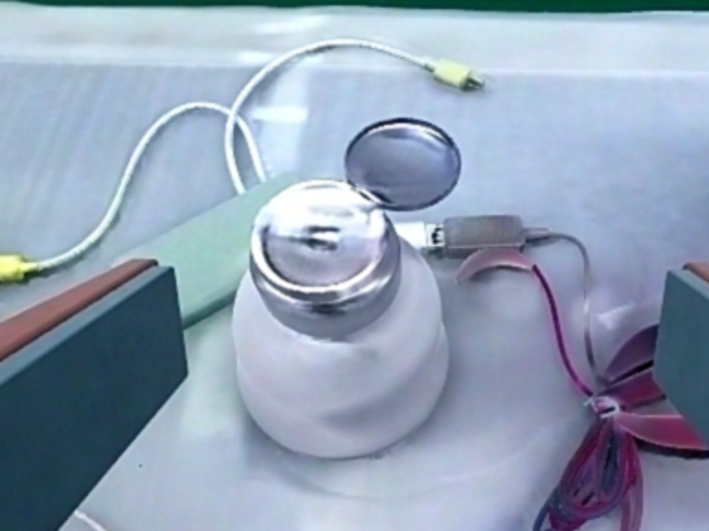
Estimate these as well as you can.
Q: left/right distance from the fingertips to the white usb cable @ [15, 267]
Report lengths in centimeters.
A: Left 18cm
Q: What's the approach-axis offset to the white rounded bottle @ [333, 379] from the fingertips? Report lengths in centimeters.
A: 7cm
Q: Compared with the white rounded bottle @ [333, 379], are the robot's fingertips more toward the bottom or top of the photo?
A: Top
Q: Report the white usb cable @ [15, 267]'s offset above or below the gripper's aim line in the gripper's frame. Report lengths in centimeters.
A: Down 4cm
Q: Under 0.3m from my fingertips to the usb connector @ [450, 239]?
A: Yes
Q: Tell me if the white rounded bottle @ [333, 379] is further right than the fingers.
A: No
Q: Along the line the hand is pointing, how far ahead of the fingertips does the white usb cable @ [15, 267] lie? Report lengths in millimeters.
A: 160mm
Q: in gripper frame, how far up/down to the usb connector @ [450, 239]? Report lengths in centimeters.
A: Down 3cm
